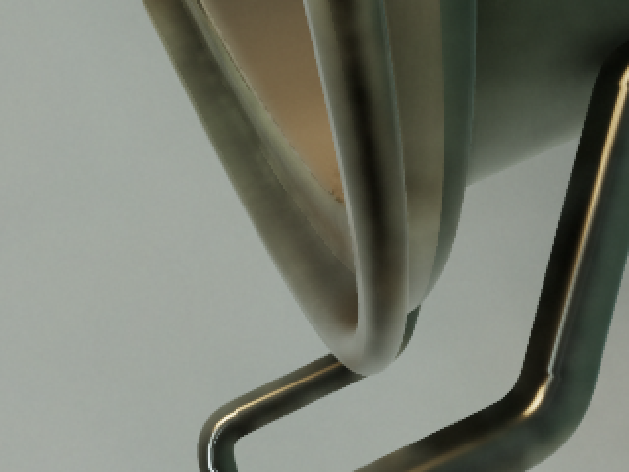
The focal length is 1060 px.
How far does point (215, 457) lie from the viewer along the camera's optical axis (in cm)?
12.1

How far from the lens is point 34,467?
0.335m

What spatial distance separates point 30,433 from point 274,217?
8.36 inches

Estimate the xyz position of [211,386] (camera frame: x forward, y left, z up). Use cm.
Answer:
(34.0, 3.3, -4.8)

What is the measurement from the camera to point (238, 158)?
16.1cm

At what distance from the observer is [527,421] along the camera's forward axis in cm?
6.2

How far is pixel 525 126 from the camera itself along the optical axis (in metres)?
0.073

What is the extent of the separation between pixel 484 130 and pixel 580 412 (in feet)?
0.061

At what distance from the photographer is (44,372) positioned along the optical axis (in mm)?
320

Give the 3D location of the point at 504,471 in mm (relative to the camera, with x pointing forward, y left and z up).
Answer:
(62, -11, -14)

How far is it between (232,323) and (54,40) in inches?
4.20

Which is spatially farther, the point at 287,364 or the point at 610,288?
the point at 287,364

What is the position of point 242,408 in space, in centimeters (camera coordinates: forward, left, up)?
(12.1, 0.8, -2.0)

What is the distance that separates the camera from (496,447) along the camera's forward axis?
62mm

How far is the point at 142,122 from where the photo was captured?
0.293 meters

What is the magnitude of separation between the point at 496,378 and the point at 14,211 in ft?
0.579

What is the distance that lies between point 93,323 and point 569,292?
10.55 inches

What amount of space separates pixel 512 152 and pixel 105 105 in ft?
0.729

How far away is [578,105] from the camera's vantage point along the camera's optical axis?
74 millimetres
